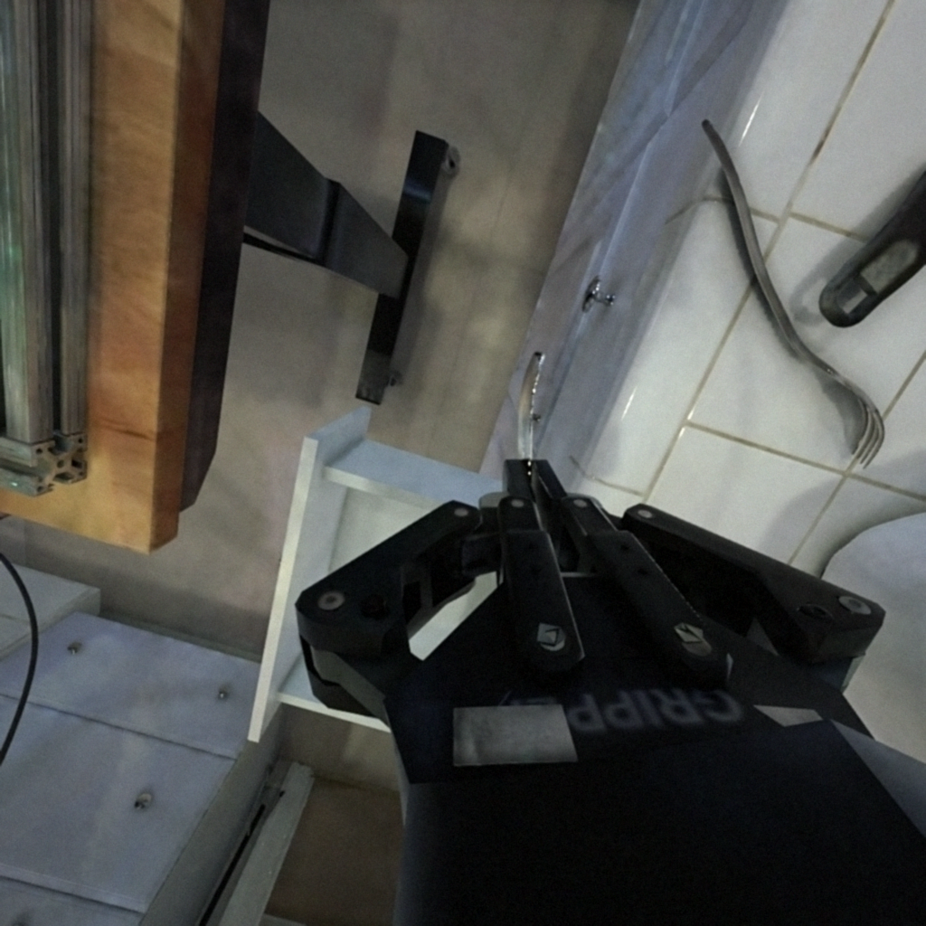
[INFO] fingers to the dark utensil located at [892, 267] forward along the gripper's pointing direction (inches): 2
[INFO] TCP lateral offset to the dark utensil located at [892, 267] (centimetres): 17 right
